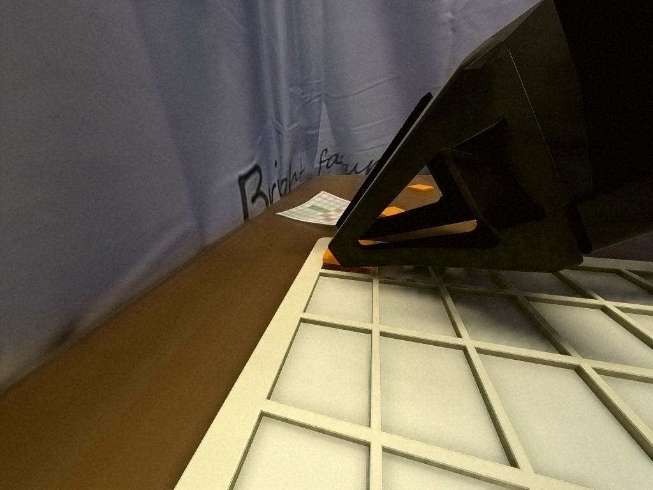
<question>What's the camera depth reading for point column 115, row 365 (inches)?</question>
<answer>Approximately 2.5 inches.</answer>
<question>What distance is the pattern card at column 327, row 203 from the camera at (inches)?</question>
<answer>Approximately 8.5 inches.</answer>
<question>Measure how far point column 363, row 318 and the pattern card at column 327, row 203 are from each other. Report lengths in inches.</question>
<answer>Approximately 6.4 inches.</answer>
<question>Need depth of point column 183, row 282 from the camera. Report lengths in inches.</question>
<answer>Approximately 4.1 inches.</answer>
